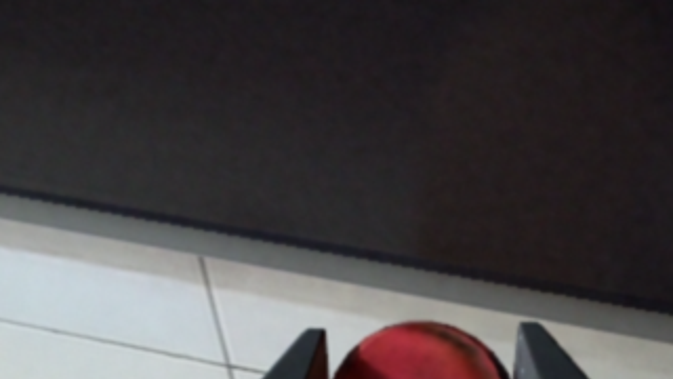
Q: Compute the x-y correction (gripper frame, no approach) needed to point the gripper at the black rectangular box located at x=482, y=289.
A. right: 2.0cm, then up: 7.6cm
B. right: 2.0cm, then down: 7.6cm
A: B.
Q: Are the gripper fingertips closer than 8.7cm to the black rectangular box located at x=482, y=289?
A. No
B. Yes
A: A.
